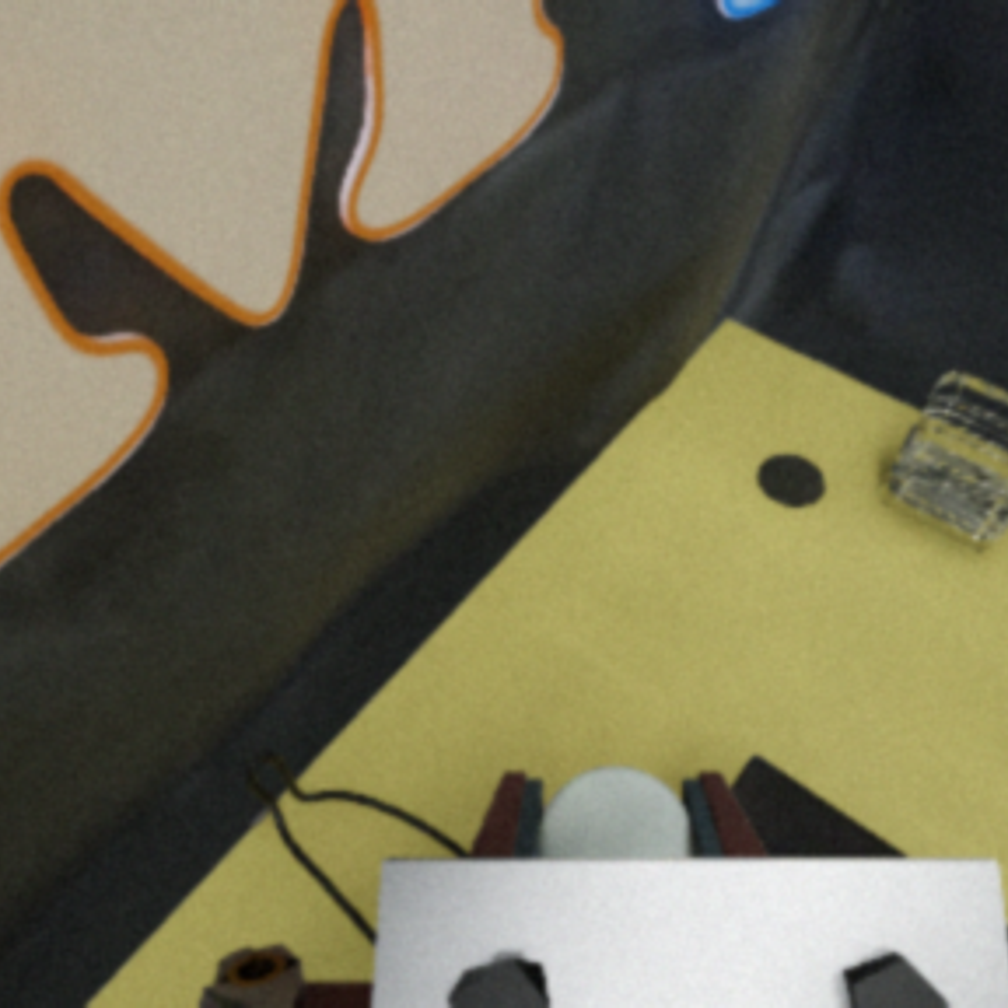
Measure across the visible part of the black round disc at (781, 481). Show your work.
True size ≈ 6.1 cm
Edge pixels: (756, 481), (825, 481)
Apparent size = 825 − 756 = 69 px
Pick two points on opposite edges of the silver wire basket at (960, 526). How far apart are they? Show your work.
True size ≈ 12.4 cm
Edge pixels: (938, 531), (1007, 392)
Apparent size = √((1007 − 938)² + (531 − 392)²) = 155 px
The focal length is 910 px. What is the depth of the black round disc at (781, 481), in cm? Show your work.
Distance = focal length × true size ÷ apparent size = 910 × 6.1 ÷ 69 = 80.4 cm
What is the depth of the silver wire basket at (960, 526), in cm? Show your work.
Distance = focal length × true size ÷ apparent size = 910 × 12.4 ÷ 155 = 72.8 cm
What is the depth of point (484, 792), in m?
0.612
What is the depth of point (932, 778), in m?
0.634
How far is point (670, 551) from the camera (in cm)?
74.3
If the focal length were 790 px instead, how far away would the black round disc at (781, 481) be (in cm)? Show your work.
Distance = focal length × true size ÷ apparent size = 790 × 6.1 ÷ 69 = 69.8 cm
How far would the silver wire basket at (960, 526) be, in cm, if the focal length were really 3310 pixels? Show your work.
Distance = focal length × true size ÷ apparent size = 3310 × 12.4 ÷ 155 = 264.8 cm
